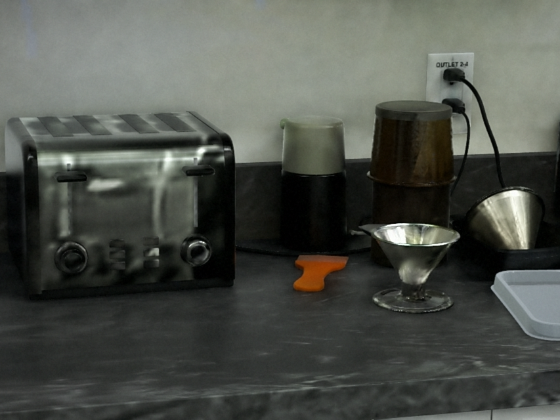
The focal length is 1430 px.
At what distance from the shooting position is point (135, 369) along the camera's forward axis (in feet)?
4.828

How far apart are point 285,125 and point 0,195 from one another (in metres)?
0.389

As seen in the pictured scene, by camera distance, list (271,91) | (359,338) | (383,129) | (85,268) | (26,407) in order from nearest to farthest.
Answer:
(26,407)
(359,338)
(85,268)
(383,129)
(271,91)

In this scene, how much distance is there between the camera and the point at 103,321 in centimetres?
162.6

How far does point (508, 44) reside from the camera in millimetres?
2045

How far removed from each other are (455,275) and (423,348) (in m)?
0.297

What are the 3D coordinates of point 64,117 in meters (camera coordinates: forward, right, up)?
(1.847, -0.279, 0.120)

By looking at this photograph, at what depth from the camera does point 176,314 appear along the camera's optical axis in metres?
1.655

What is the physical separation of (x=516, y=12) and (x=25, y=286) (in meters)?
0.810

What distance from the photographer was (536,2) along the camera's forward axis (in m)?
2.041

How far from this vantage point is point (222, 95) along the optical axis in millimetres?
1958

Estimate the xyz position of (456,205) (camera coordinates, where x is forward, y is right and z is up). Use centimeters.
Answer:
(206.1, 25.5, 0.6)

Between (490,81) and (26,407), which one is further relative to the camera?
(490,81)

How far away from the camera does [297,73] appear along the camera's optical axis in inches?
77.84

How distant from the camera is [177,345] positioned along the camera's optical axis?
1548mm

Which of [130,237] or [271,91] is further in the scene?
[271,91]

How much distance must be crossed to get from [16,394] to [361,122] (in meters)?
0.783
